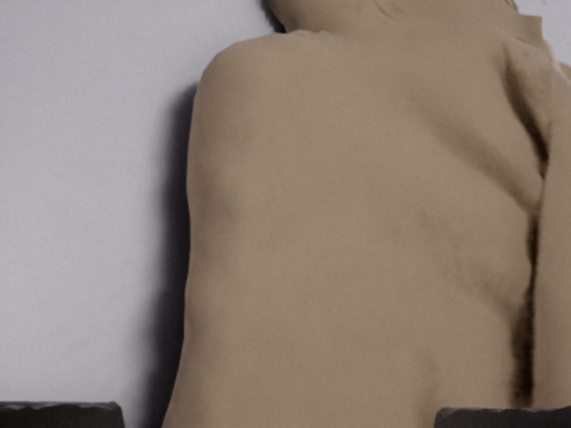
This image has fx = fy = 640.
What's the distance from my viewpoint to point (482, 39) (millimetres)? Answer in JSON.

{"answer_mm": 216}

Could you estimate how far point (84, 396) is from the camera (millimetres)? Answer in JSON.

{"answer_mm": 118}

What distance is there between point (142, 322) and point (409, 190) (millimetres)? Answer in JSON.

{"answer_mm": 76}

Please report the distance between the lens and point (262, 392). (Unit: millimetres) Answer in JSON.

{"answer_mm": 117}

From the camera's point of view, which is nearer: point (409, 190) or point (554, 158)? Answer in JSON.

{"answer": "point (409, 190)"}

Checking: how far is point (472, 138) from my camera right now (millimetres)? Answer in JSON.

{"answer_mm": 188}

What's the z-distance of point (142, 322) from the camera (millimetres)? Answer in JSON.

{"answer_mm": 131}

